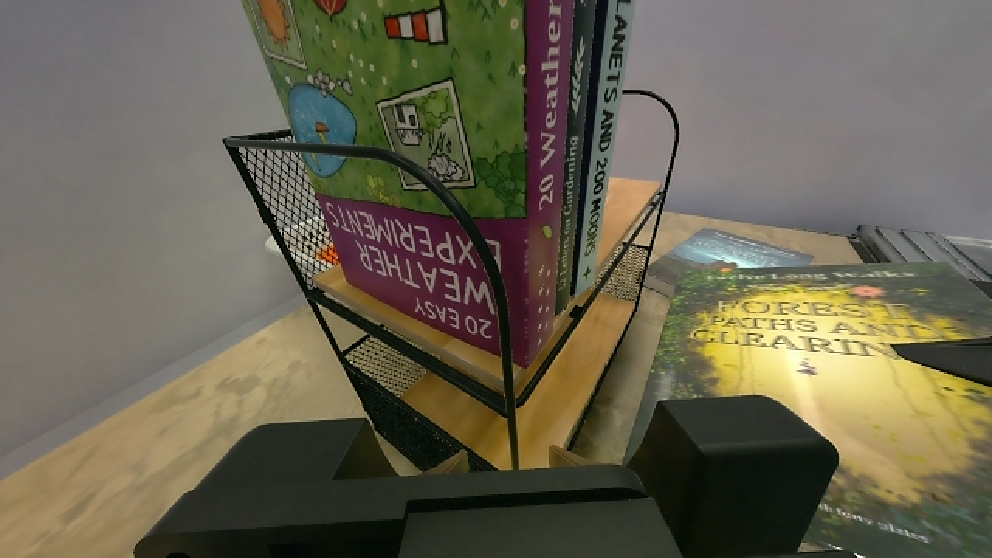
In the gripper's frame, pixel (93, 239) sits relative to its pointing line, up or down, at 66mm up.
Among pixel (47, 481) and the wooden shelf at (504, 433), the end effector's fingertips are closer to the wooden shelf at (504, 433).
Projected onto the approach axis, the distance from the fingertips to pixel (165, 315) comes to 211mm.
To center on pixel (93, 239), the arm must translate left.
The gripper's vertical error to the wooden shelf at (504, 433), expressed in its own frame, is 82mm down.
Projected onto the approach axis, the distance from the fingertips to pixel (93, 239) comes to 187mm.
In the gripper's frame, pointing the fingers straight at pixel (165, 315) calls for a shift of 379mm left and 28mm down.
